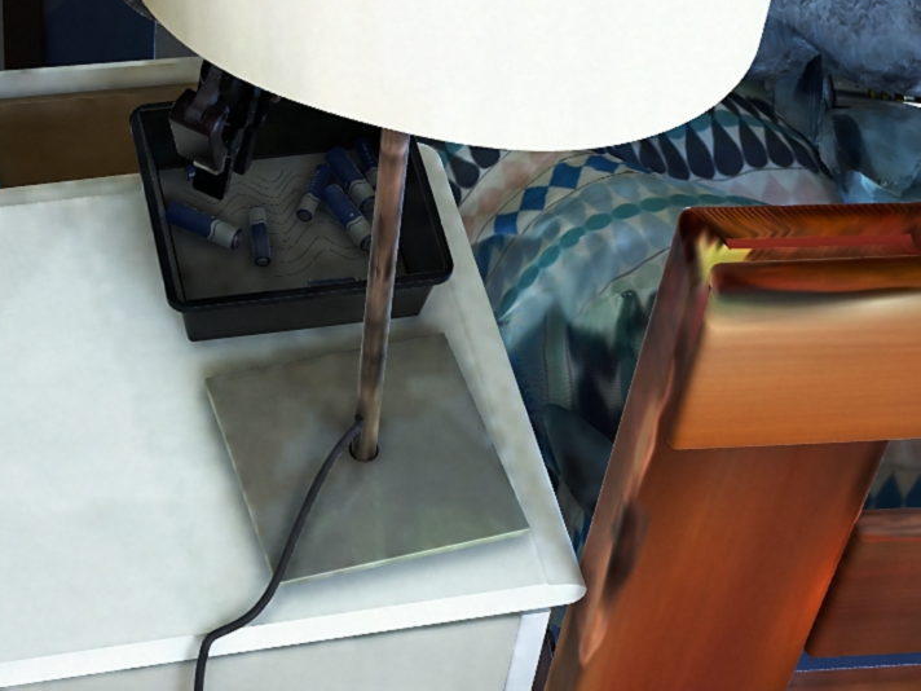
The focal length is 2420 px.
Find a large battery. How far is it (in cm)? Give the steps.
Location: (228, 234)
Opposite edges: (166, 209), (240, 240)
Size in pixels = sqrt((240 - 166)^2 + (240 - 209)^2) = 80 px
True size: about 5.1 cm
Distance = focal length * true size / size in pixels = 2420 * 5.1 / 80 = 154.3 cm
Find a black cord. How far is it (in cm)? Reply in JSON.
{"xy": [199, 687], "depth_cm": 132.6}
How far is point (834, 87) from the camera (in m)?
1.692
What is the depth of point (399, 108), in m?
1.028
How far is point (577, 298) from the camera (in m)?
1.501
